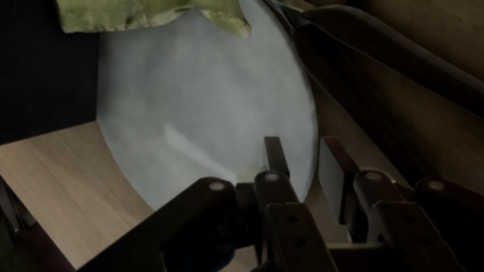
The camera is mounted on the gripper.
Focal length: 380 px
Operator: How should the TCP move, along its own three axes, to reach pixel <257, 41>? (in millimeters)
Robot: Left: 17 millimeters / up: 46 millimeters / forward: 30 millimeters.
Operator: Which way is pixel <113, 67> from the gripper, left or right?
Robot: Left.
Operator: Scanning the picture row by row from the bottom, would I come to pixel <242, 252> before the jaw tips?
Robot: Yes.
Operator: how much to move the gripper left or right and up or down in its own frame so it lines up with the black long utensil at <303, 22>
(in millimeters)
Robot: Right: 2 millimeters / up: 57 millimeters.
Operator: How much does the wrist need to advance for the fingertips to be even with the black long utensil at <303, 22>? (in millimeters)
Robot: 13 millimeters.
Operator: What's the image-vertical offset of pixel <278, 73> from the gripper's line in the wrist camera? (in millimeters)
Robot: Up: 32 millimeters.
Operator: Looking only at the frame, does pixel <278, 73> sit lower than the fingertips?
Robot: No.
